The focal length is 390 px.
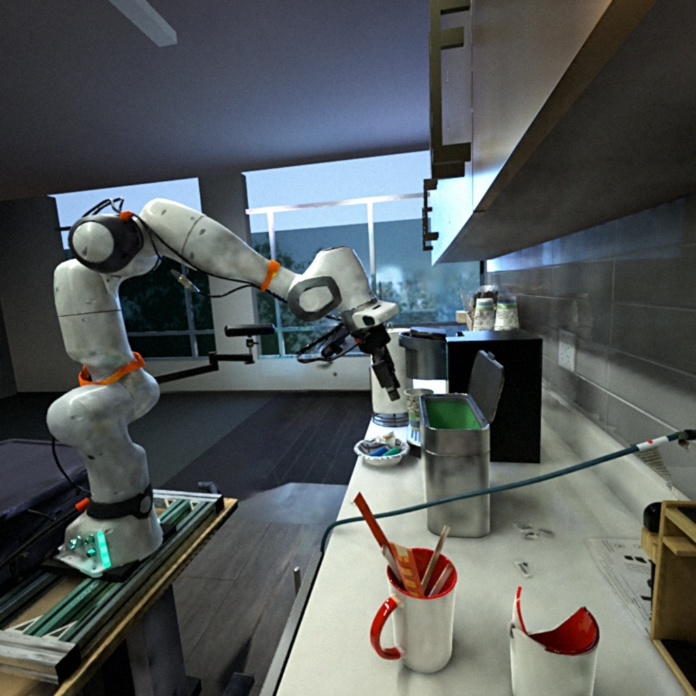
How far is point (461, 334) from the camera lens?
1183 millimetres

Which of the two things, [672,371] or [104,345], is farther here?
[104,345]

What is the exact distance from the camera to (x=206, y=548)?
2085 millimetres

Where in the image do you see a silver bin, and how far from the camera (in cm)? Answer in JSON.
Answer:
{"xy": [461, 454], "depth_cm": 70.7}

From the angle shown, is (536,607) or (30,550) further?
(30,550)

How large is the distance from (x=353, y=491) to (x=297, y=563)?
1.277 m

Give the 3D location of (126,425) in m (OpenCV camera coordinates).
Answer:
(-0.457, 0.159, 0.800)

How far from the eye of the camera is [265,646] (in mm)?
1488

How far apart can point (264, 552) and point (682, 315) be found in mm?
2046

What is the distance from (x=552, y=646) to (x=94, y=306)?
0.907 m

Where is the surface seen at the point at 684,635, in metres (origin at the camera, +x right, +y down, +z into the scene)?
(0.428, 0.366, 0.493)

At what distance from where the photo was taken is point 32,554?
842 mm

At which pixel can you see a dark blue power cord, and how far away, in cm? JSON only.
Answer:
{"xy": [455, 497], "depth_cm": 66.7}

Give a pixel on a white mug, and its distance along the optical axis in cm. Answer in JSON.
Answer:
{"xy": [559, 657], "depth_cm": 38.7}

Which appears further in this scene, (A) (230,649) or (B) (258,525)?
(B) (258,525)

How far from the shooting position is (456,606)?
0.579 meters

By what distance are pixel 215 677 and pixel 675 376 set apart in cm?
168.7

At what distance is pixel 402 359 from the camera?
51.21 inches

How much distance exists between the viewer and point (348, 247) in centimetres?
79.9

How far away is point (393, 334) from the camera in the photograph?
1284 mm
